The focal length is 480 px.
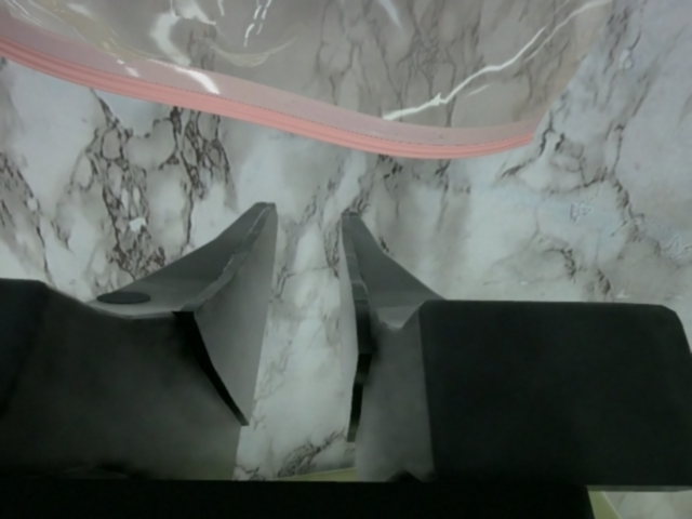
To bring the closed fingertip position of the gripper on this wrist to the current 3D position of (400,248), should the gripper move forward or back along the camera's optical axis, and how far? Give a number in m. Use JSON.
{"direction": "forward", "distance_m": 0.080}

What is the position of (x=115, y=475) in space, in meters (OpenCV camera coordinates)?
(-0.025, 0.024, 0.053)

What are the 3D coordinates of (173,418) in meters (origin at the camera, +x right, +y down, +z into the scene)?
(-0.024, 0.023, 0.068)

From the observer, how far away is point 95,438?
0.045m

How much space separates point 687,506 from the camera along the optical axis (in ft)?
0.875

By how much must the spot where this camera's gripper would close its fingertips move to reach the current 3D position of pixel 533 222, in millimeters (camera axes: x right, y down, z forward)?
(95, -2, 74)

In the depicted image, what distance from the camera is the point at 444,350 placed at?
36mm

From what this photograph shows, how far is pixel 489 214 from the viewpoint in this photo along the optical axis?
0.697ft

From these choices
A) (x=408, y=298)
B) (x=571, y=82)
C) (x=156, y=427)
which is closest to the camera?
(x=156, y=427)

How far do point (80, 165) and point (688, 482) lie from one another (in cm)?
23.4

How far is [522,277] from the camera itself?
0.222m

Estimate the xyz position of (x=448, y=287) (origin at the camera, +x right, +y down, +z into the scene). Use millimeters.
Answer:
(48, 13, 225)

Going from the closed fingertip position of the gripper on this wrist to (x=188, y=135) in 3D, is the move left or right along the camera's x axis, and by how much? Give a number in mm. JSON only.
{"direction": "left", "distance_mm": 55}

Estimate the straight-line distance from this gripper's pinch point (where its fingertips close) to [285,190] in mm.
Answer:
76

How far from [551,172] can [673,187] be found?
0.172 feet

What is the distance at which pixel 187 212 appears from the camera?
0.217 metres

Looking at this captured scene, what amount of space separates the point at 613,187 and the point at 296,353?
0.163 metres

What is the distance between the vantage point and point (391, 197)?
0.693 feet

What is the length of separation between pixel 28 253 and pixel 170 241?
0.069m

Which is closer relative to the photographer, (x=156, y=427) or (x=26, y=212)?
(x=156, y=427)

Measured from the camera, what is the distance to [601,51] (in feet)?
0.617

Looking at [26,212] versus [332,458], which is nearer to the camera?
[26,212]

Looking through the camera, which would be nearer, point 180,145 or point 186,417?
point 186,417

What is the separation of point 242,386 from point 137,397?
0.185ft

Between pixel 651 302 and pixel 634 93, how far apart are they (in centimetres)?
9.6

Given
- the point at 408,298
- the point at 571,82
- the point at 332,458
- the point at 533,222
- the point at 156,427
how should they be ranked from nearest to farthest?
1. the point at 156,427
2. the point at 408,298
3. the point at 571,82
4. the point at 533,222
5. the point at 332,458

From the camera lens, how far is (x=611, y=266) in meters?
0.219
